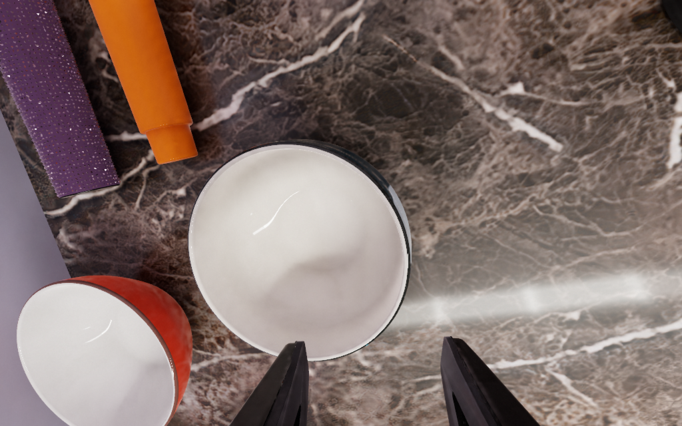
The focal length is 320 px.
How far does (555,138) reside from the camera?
0.177m

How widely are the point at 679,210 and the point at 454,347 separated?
0.180m

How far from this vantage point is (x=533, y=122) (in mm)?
177

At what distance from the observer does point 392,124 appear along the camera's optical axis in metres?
0.192

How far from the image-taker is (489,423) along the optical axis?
6.1cm

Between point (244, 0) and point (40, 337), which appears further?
point (40, 337)

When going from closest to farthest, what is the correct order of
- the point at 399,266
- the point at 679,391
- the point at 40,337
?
the point at 399,266
the point at 679,391
the point at 40,337

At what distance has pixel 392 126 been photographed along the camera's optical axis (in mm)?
192

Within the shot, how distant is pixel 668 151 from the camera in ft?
0.553

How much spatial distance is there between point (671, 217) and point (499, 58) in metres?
0.127

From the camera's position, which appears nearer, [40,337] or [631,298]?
[631,298]

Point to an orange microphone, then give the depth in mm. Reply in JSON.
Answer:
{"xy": [139, 18], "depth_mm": 178}

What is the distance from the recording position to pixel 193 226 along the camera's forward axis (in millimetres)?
161

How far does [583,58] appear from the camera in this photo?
16.6 cm

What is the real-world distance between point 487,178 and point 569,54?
7.3 cm

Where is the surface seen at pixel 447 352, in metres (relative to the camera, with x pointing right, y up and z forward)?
(0.030, -0.039, 0.090)

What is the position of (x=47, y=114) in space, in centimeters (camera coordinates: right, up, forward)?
(-17.7, 5.9, 19.4)

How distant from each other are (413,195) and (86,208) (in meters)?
0.247

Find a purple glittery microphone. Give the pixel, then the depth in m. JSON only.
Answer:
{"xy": [75, 132], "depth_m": 0.202}
